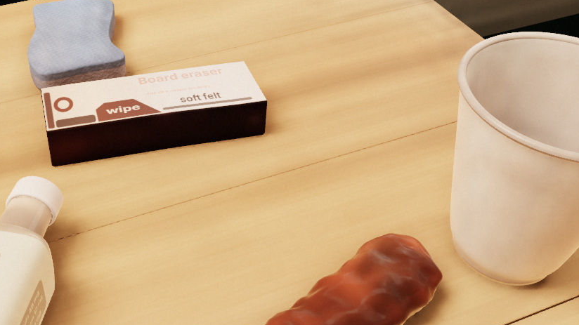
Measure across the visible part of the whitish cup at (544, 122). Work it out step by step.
Physical size: about 14.0 cm
Edges: (536, 282), (549, 33)
Apparent size = sqrt((549 - 536)^2 + (282 - 33)^2) = 249 px
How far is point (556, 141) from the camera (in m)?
0.430
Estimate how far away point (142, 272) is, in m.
0.432
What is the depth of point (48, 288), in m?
0.397
